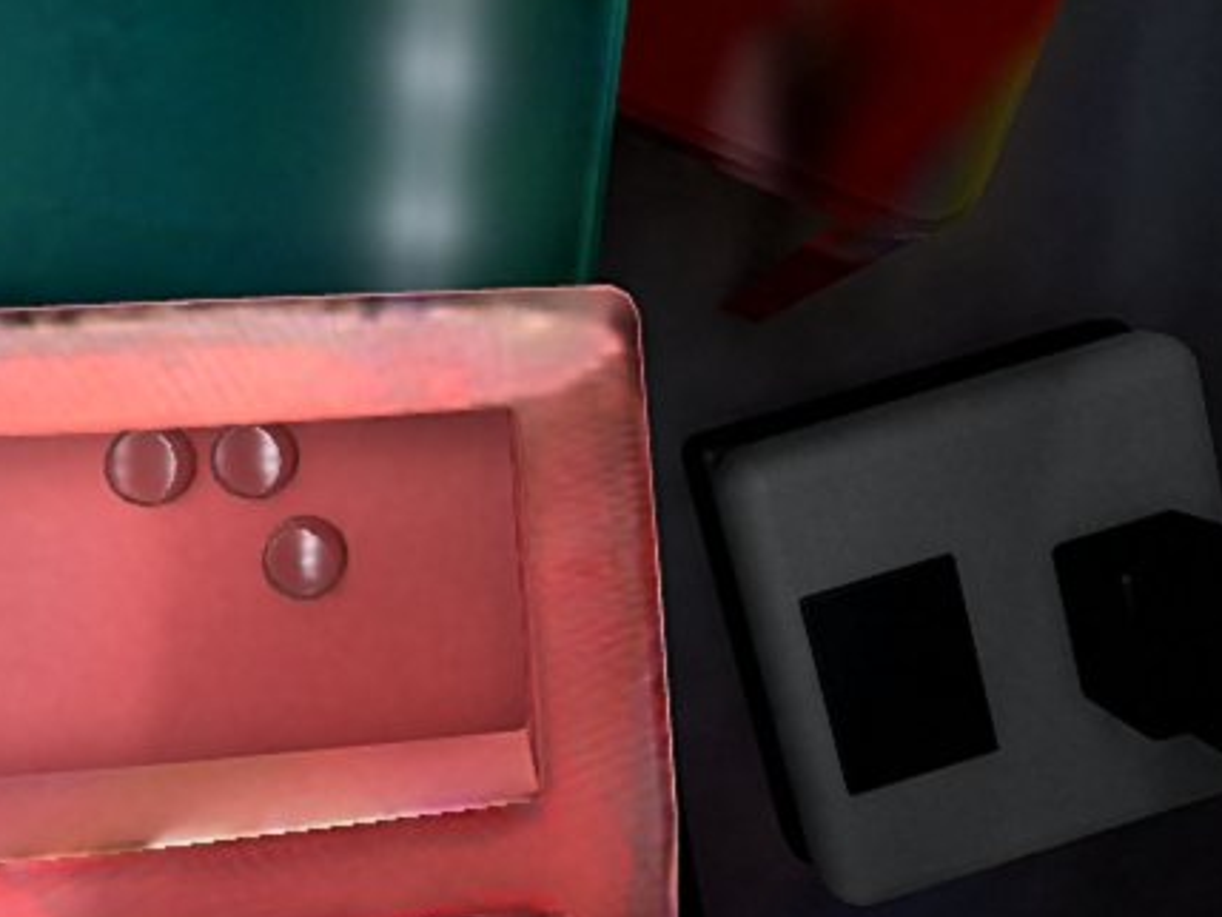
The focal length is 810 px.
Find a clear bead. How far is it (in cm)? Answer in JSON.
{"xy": [252, 448], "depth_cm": 13.4}
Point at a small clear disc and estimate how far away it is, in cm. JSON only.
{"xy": [306, 565], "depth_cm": 13.7}
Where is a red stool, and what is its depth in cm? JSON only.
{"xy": [838, 15], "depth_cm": 47.2}
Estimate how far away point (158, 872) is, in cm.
12.1
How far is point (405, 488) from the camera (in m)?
0.142
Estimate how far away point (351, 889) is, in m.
0.125
